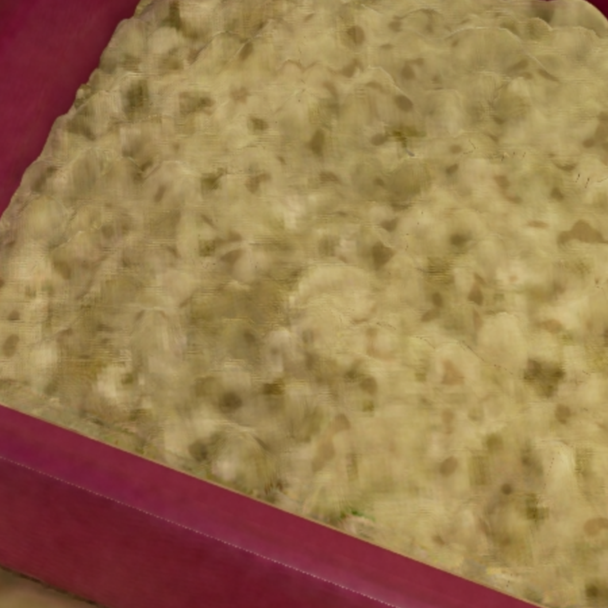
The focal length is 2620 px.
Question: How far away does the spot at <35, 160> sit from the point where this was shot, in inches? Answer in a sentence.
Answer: The spot at <35, 160> is at a depth of 22.3 inches.

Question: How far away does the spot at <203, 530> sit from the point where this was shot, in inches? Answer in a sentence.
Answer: The spot at <203, 530> is at a depth of 18.8 inches.

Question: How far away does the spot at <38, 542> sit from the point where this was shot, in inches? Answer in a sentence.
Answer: The spot at <38, 542> is at a depth of 20.7 inches.

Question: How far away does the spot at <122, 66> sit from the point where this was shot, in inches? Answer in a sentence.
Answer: The spot at <122, 66> is at a depth of 22.9 inches.

